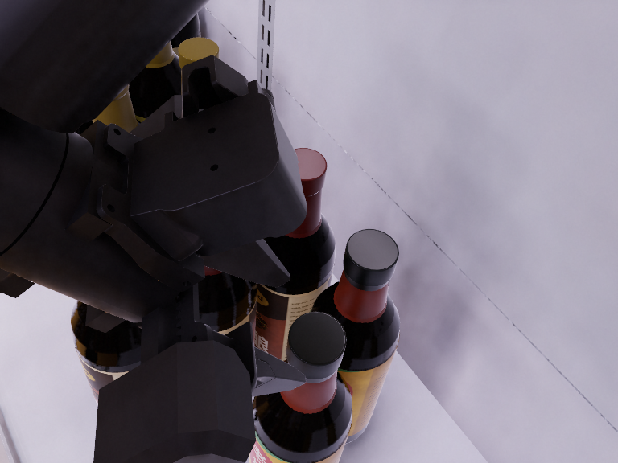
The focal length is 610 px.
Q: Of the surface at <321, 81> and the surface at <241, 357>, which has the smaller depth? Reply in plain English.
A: When the surface at <321, 81> and the surface at <241, 357> are compared by distance to the camera, the closer is the surface at <241, 357>.
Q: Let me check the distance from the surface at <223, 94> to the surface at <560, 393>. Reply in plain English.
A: The Euclidean distance from the surface at <223, 94> to the surface at <560, 393> measures 32.9cm.
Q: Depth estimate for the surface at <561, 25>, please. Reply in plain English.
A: From the lens, the surface at <561, 25> is about 31.6cm away.
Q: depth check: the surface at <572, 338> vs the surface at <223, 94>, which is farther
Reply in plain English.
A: Of the surface at <572, 338> and the surface at <223, 94>, the one sitting further away is the surface at <572, 338>.
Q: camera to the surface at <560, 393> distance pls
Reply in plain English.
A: In camera coordinates, the surface at <560, 393> has a depth of 42.8cm.
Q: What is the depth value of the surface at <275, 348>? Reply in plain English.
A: The surface at <275, 348> has a depth from the camera of 53.6cm.
